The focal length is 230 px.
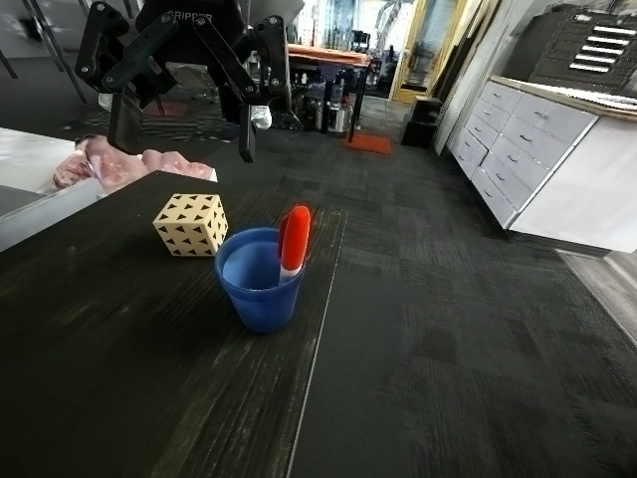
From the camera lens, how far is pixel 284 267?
0.175 meters

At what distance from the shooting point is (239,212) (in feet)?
1.219

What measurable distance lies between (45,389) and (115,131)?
0.205 metres

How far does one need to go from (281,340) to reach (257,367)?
3.1 cm

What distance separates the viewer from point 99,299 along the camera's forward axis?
0.776 ft

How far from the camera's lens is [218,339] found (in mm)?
218

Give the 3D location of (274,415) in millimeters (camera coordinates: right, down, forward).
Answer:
(-35, 138, 178)

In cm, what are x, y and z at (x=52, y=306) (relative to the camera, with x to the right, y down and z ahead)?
(-26.5, 6.7, 22.6)

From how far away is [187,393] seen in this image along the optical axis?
0.183m

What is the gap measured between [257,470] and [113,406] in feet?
0.390

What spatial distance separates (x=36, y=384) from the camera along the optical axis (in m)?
0.178

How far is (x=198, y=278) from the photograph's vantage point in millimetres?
268

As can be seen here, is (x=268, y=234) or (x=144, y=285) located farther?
(x=144, y=285)

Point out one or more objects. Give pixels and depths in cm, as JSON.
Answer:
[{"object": "blue cup", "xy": [255, 287], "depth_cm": 25.7}, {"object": "puzzle cube", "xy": [193, 216], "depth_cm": 26.1}]

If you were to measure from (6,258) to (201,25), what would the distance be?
1.127 feet

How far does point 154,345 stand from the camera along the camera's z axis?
208 millimetres

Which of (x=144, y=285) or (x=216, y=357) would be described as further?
(x=144, y=285)

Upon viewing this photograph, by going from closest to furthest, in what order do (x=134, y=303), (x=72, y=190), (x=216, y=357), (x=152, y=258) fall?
(x=216, y=357), (x=134, y=303), (x=152, y=258), (x=72, y=190)
